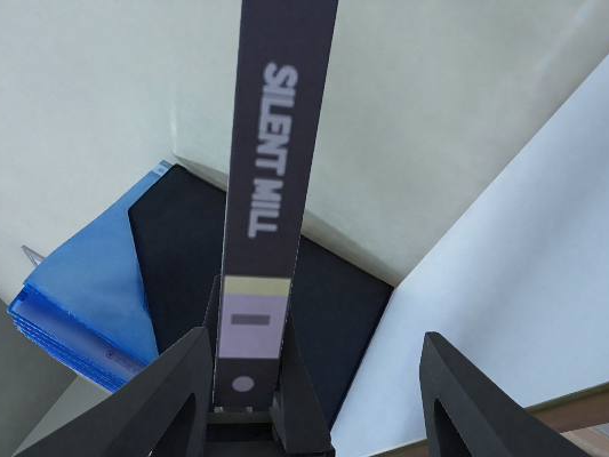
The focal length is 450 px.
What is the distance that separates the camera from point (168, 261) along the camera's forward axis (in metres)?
0.515

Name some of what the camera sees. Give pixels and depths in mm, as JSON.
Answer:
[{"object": "blue folders", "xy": [105, 297], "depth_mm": 478}, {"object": "black book", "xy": [258, 211], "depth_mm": 156}]

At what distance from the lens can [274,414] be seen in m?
0.226

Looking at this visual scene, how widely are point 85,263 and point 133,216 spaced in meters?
0.077

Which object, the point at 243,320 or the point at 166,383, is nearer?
the point at 166,383

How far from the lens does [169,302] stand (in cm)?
49.3

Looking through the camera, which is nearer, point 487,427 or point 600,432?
point 487,427

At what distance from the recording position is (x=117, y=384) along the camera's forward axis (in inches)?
18.43

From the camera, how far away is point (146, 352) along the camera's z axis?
0.469 m

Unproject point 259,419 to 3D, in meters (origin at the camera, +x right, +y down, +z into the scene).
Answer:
(-0.023, 0.101, 0.237)

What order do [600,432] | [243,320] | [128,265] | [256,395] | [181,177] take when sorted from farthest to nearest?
[181,177]
[128,265]
[600,432]
[256,395]
[243,320]

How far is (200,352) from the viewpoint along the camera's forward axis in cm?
10.1

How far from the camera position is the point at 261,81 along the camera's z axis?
0.135m

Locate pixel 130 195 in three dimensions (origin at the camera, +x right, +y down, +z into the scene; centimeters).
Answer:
(-21.1, -4.0, 55.2)

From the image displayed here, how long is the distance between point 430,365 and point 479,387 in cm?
2.2

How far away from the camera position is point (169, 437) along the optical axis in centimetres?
9.5

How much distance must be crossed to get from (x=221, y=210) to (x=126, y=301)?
15.7 cm

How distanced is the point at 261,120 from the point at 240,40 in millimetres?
24
